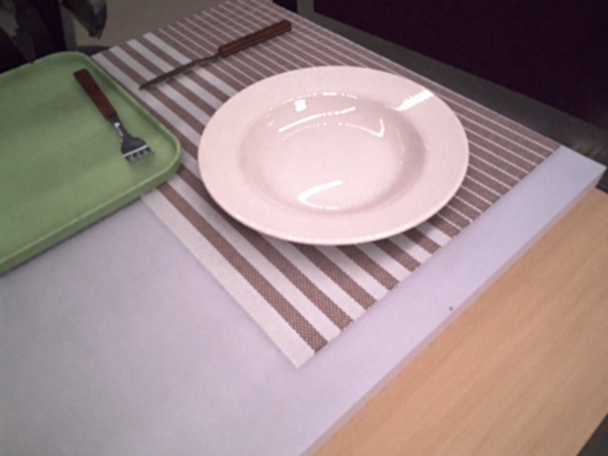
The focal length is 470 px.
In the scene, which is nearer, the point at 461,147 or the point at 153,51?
the point at 461,147

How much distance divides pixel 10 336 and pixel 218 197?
6.66 inches

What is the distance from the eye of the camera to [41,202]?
15.40 inches

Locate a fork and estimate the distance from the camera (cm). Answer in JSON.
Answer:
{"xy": [133, 143], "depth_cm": 43.0}

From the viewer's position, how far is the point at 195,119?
0.46 meters

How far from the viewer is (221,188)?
0.35 m

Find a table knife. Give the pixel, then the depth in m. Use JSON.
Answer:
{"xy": [248, 42], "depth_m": 0.537}

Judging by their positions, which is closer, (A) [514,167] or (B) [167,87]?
(A) [514,167]

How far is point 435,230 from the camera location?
35.5cm

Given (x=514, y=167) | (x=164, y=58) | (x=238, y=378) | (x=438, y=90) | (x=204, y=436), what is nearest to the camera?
(x=204, y=436)

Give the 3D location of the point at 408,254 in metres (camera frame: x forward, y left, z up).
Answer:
(0.342, -0.076, -0.019)

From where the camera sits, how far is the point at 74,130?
1.485 feet

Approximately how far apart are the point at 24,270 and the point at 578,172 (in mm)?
450

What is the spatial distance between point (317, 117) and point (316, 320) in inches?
8.02

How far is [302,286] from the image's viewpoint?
0.33m

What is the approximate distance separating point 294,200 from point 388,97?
0.443 feet

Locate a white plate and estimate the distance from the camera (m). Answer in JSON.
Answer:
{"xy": [374, 142], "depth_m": 0.408}

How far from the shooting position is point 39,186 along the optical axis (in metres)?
0.40

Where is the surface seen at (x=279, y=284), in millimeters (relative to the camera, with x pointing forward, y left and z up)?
(331, 18, -40)

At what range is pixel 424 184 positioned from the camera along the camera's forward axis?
34.4 cm
